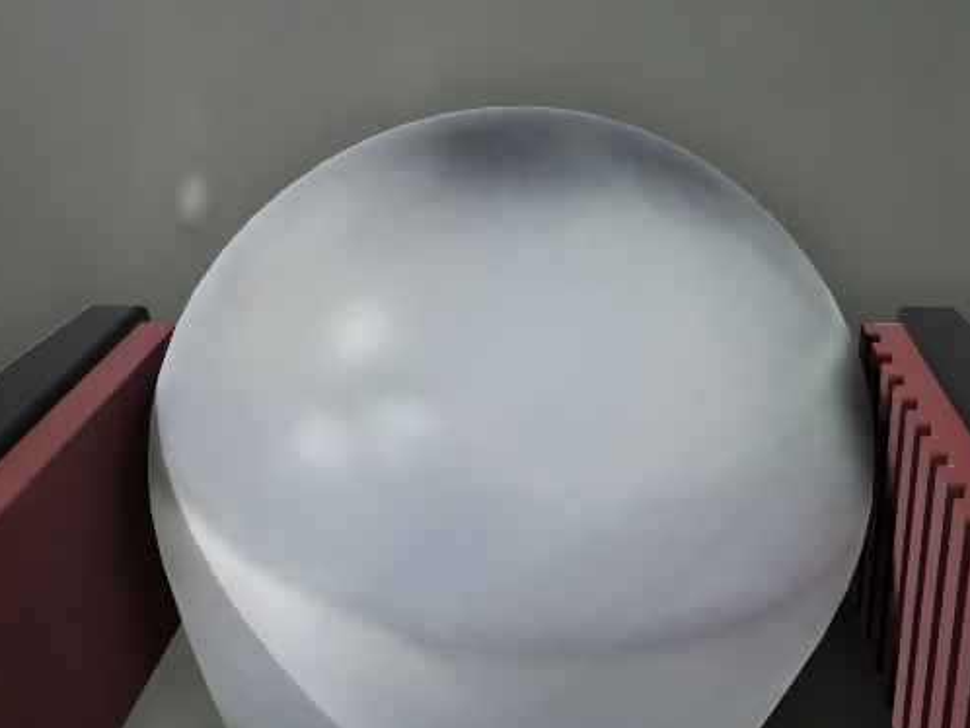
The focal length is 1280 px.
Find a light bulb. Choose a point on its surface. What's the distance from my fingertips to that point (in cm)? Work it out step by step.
Where the fingertips would meet: at (525, 441), depth ≈ 10.2 cm
Light bulb: at (524, 450), depth ≈ 7.3 cm
Forward = object depth − fingertip depth = 7.3 − 10.2 = -2.9 cm
Right of the fingertips ≈ 0.2 cm
Down from the fingertips ≈ -0.1 cm
Total distance = √(forward² + right² + down²) = √((-2.9)² + 0.2² + (-0.1)²) = 2.9 cm
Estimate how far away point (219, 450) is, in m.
0.078
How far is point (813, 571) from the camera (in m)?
0.083
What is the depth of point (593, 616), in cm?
7.4
